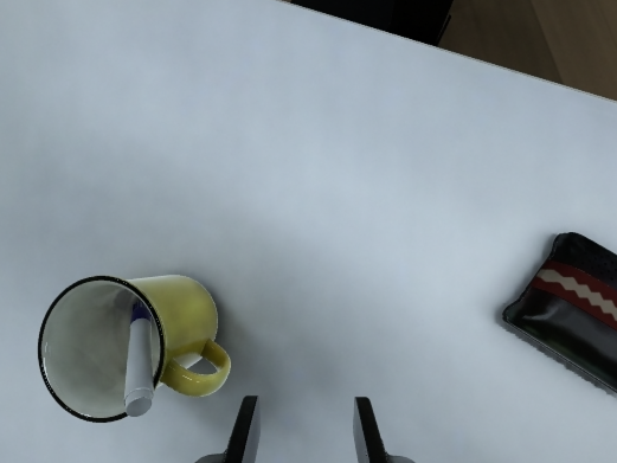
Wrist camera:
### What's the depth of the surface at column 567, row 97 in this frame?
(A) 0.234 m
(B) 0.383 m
A

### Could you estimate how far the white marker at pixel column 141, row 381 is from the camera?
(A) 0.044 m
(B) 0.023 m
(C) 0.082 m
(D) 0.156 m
D

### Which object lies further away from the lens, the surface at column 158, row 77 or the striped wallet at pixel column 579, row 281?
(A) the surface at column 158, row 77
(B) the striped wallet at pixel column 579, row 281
A

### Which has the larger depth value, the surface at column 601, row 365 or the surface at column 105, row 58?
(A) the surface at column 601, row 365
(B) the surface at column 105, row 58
B

